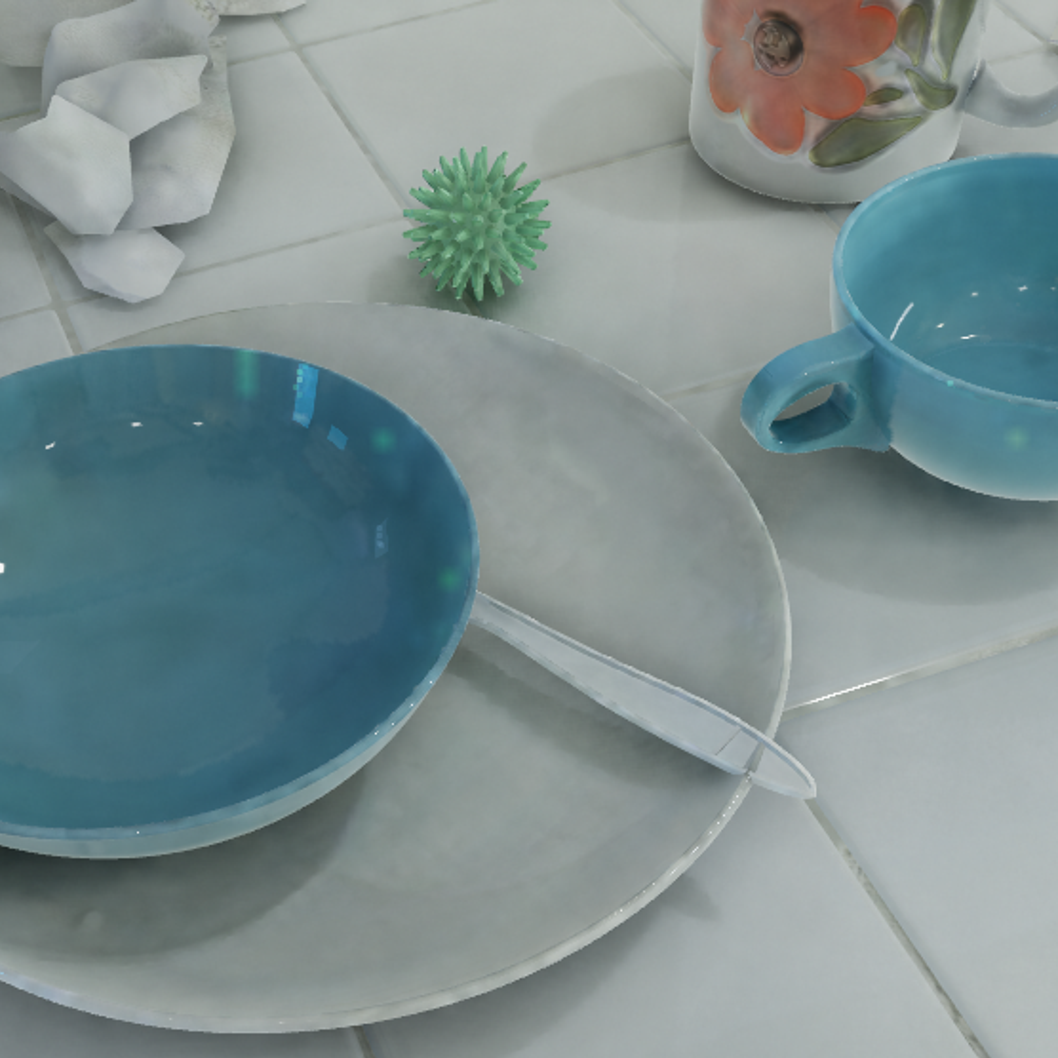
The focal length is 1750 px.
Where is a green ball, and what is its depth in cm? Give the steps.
Location: (476, 200)
Edge pixels: (403, 215), (544, 228)
Apparent span = √((544 - 403)² + (228 - 215)²) = 142 px
Real span ≈ 4.0 cm
Depth = focal length · real span / apparent span = 1750 · 4.0 / 142 = 49.3 cm
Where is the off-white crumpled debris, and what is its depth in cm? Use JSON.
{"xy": [145, 92], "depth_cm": 54.4}
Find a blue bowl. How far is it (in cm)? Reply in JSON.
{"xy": [63, 644], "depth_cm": 40.7}
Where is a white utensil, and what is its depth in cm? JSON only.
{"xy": [577, 661], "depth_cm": 38.0}
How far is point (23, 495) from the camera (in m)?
0.417
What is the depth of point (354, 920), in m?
0.354
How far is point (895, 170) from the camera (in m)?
0.514
